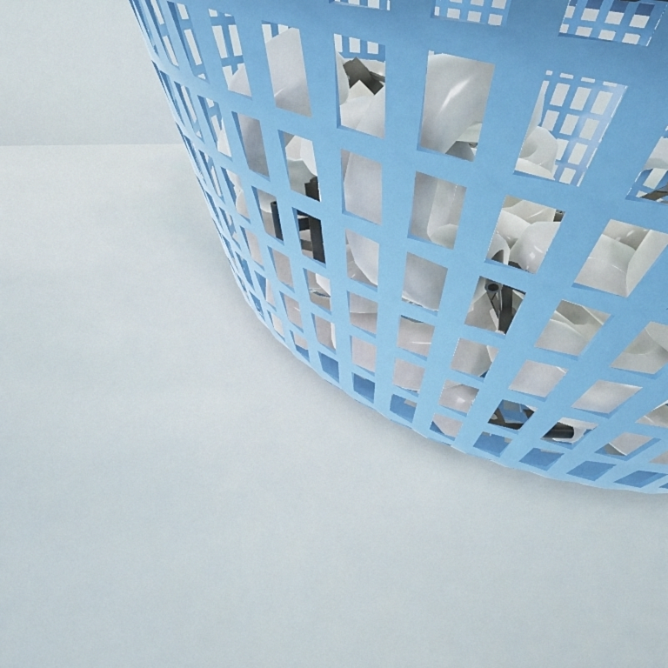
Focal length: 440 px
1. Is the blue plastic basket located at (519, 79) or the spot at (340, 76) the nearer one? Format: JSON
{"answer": "blue plastic basket located at (519, 79)"}
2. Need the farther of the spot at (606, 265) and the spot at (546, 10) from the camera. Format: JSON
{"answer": "spot at (606, 265)"}
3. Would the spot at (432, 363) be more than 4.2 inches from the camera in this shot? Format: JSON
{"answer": false}
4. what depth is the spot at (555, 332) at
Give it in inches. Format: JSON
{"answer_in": 2.9}
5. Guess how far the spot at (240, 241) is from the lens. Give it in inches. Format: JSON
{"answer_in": 3.8}
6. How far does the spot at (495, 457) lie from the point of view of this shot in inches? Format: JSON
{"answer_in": 3.6}
